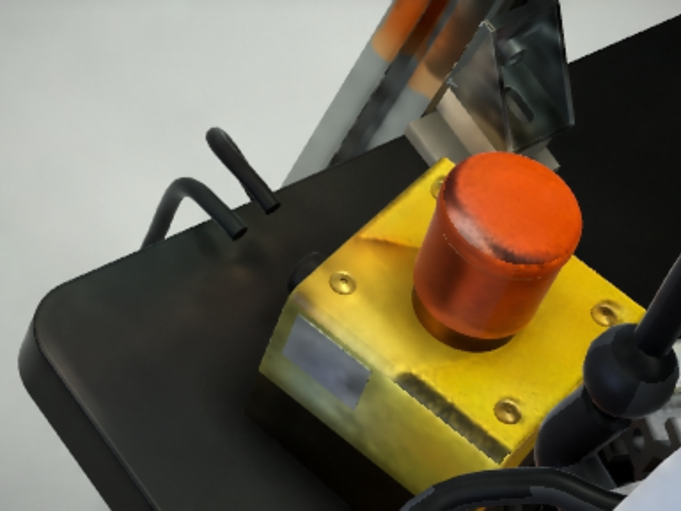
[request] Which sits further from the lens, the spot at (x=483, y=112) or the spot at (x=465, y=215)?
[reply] The spot at (x=483, y=112)
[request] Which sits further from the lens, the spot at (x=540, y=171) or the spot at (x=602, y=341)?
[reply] The spot at (x=540, y=171)
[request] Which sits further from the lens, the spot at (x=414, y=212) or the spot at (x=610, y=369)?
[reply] The spot at (x=414, y=212)
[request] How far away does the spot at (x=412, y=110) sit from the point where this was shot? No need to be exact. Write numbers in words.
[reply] Ninety-three centimetres
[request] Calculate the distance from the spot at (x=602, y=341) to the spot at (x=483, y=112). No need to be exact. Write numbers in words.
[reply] Forty-one centimetres
